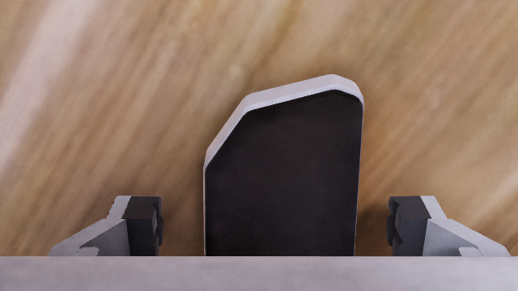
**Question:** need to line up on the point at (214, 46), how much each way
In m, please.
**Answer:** Left: 0.021 m; up: 0.053 m.

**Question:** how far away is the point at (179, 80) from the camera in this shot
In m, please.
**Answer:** 0.200 m.

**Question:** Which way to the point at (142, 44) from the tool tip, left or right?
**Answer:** Left.

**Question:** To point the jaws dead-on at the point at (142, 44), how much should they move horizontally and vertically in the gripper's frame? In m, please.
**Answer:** Left: 0.046 m; up: 0.054 m.

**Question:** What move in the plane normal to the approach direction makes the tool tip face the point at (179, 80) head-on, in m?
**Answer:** Left: 0.034 m; up: 0.041 m.

